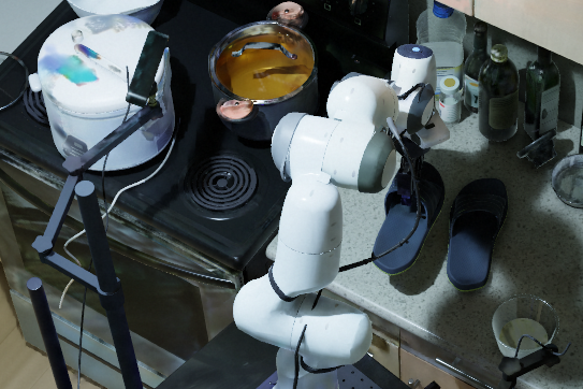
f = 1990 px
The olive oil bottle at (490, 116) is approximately eight centimetres in width.
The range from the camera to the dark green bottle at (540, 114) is four hundred fourteen centimetres.
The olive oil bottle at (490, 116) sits four hundred sixteen centimetres from the camera.
